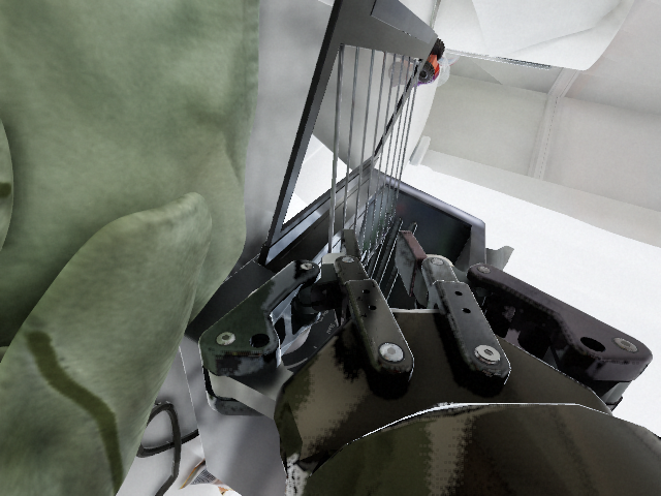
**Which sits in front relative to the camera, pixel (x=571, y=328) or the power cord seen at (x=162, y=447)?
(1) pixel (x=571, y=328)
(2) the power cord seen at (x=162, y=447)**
(1)

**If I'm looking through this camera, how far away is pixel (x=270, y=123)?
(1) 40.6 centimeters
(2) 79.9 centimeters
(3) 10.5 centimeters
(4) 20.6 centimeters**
(4)

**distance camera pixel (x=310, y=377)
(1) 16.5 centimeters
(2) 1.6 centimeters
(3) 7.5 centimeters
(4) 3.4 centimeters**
(3)

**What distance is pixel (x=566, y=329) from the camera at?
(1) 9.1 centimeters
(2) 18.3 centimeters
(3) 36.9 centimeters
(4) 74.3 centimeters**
(1)

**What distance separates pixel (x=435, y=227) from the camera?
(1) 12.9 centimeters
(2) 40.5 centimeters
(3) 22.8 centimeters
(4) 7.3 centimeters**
(2)

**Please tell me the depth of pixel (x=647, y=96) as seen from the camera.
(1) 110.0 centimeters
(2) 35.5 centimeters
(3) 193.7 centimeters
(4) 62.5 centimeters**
(1)

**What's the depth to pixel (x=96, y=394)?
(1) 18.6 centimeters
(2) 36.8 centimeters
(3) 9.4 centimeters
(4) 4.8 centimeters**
(3)

